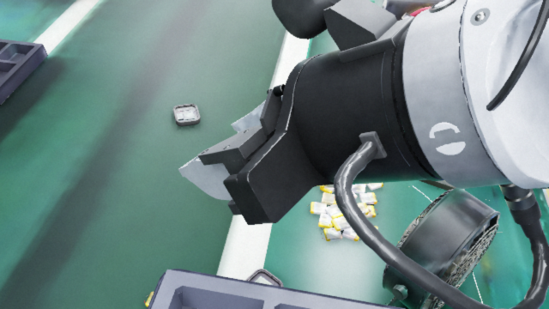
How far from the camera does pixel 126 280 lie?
1.794 ft

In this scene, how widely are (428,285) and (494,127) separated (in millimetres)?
63

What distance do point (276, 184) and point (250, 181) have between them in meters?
0.015

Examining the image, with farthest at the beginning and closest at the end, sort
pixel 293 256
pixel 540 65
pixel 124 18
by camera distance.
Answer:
pixel 124 18 → pixel 293 256 → pixel 540 65

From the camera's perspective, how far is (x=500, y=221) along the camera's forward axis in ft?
2.030

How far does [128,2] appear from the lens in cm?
103.6

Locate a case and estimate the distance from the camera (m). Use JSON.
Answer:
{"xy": [183, 112], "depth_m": 0.761}

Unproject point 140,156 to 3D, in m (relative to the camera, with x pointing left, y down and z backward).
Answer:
(0.178, 0.003, -0.693)

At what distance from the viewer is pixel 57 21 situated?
3.147 feet

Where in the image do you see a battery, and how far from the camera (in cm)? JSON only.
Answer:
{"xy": [316, 206], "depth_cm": 61.7}

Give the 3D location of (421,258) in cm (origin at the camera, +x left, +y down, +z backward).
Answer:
(-12.6, 8.9, -44.6)

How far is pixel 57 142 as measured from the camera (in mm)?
708

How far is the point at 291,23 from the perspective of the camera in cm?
23.2

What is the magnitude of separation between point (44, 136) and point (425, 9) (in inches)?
24.69

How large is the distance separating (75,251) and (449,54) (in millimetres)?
499

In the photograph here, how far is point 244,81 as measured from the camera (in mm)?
839

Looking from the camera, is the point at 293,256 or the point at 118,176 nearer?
the point at 293,256

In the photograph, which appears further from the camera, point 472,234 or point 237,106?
point 237,106

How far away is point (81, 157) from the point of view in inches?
27.04
